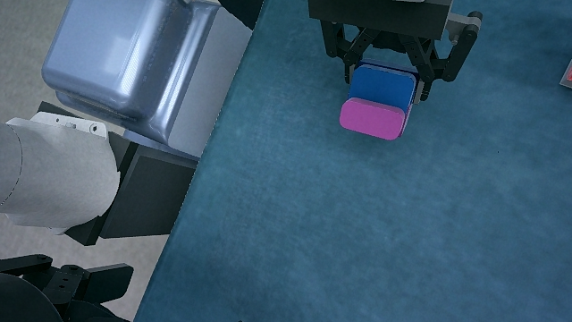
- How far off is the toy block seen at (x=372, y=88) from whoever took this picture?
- 356 mm
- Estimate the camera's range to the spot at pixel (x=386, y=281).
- 428 mm
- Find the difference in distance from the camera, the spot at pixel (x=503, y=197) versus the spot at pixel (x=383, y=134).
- 58 mm
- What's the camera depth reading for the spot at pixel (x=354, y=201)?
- 453 mm
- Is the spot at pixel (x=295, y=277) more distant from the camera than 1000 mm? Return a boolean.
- False
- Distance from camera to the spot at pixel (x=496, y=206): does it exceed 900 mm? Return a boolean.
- False
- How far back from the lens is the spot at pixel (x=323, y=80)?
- 489 mm
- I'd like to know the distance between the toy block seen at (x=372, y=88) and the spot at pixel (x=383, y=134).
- 48 mm
